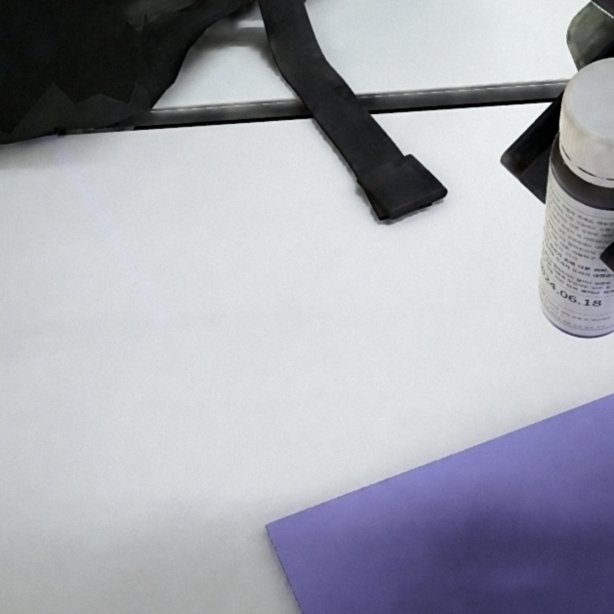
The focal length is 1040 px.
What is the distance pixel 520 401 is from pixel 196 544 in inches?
4.88

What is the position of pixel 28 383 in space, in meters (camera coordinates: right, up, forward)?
(-0.108, -0.030, 0.408)

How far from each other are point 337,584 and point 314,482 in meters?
0.043

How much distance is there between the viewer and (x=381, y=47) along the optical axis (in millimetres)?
573

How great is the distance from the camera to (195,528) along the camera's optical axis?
0.347 m

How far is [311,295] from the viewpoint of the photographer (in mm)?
427

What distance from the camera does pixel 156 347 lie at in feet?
1.360

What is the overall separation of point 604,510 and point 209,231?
218mm

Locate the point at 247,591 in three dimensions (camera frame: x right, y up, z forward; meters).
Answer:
(-0.019, -0.089, 0.327)

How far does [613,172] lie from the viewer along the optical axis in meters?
0.190

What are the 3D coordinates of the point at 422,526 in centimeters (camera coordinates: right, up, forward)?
(3.7, -7.0, 33.4)

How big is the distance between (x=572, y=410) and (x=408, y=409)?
58 millimetres

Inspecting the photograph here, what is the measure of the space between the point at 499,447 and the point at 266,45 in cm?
32.0

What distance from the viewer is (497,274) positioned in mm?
423

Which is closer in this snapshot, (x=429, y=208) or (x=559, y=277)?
(x=559, y=277)

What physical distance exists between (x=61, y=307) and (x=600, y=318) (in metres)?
0.264

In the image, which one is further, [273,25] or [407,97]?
[273,25]

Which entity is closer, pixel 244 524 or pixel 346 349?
pixel 244 524

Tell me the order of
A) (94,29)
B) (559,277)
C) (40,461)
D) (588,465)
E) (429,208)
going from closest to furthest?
(559,277) < (588,465) < (40,461) < (429,208) < (94,29)

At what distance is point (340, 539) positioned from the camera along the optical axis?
0.334 meters

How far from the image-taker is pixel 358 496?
1.133 feet

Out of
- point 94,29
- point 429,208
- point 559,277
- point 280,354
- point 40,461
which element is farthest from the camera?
point 94,29

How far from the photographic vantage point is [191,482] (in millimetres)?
362
